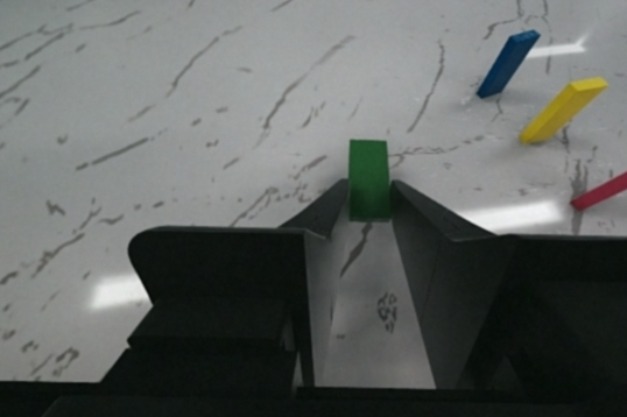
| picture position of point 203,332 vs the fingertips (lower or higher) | Lower |
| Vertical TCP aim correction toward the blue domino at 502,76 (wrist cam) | Up |
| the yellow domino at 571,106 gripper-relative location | Right by 5 inches, up by 1 inch, forward by 2 inches |
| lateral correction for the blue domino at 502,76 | Right |
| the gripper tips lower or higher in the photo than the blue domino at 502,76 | Lower |
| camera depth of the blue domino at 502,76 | 7 inches |
